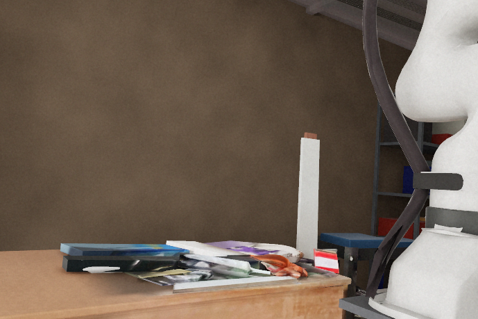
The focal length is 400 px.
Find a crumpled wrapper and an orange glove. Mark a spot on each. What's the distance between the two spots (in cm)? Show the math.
Crumpled wrapper: at (200, 275), depth ≈ 107.7 cm
Orange glove: at (297, 270), depth ≈ 120.6 cm
Difference across the image ≈ 27.6 cm
Depth difference = 120.6 − 107.7 = 12.9 cm
Distance = √(difference across the image² + depth difference²) = √(27.6² + 12.9²) = 30.5 cm
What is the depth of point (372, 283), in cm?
54.7
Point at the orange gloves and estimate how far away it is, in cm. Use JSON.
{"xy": [282, 260], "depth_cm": 123.4}
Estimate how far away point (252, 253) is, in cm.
139.5
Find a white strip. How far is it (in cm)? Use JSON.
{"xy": [270, 280], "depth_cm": 112.0}
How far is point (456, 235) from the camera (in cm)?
53.7
